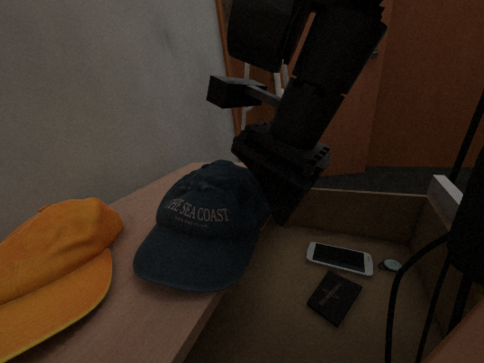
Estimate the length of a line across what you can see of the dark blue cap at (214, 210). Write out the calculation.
Real size ~ 19.4 cm
Opposite edges: (177, 289), (237, 165)
Size in the image = sqrt((237 - 177)**2 + (289 - 165)**2) = 138 px
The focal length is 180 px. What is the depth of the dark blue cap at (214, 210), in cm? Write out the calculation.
Depth = focal length * real size / size in the image = 180 * 19.4 / 138 = 25.3 cm
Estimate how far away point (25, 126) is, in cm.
38.4
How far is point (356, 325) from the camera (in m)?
0.300
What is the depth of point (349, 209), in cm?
44.9
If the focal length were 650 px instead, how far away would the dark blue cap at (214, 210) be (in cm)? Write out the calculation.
Depth = focal length * real size / size in the image = 650 * 19.4 / 138 = 91.4 cm
